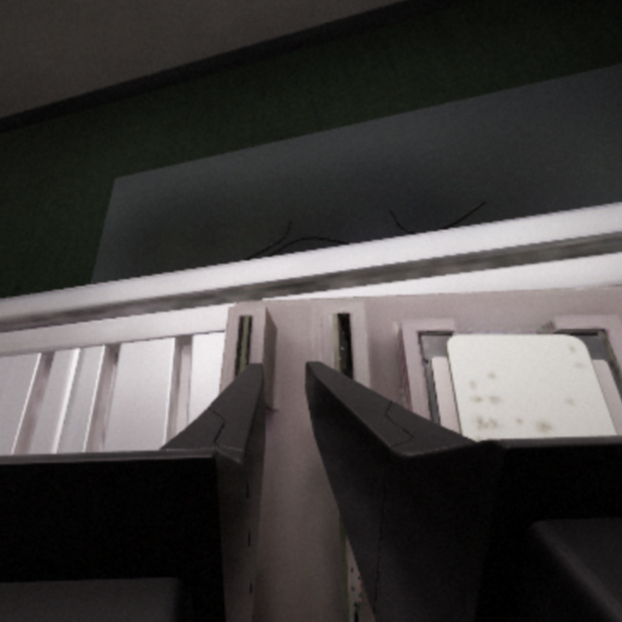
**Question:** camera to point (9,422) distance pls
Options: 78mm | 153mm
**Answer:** 153mm

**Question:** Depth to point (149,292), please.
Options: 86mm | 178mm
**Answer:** 178mm

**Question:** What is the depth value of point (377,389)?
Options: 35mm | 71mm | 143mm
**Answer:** 143mm

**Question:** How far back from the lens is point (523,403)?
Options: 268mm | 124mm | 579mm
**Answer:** 124mm

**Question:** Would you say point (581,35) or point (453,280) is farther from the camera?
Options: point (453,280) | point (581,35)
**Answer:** point (581,35)

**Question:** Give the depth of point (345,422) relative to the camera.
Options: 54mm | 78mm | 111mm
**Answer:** 78mm

